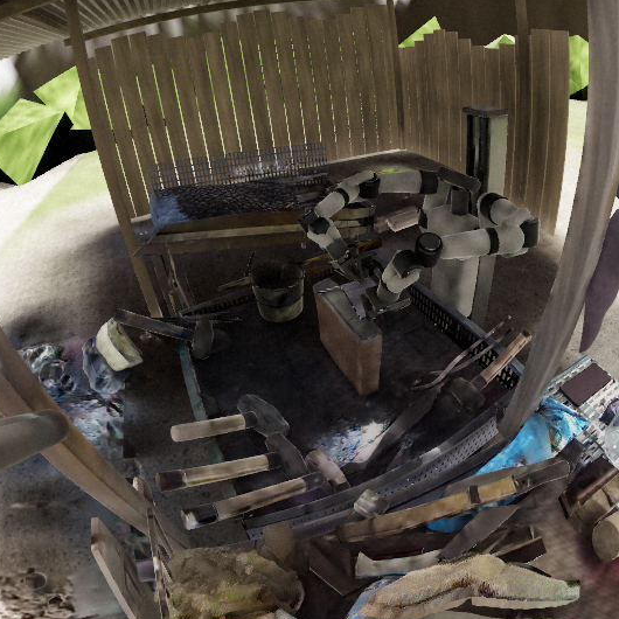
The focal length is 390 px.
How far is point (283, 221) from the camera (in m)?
1.566
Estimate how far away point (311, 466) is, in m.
0.905
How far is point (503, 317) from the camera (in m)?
1.946
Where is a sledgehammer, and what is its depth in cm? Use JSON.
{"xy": [290, 459], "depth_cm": 90.7}
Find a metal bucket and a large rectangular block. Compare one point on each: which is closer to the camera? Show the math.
Metal bucket: pixel (280, 283), depth: about 152.3 cm
Large rectangular block: pixel (357, 349), depth: about 104.9 cm
Compare the depths: 104.9 < 152.3
Closer to the camera: large rectangular block
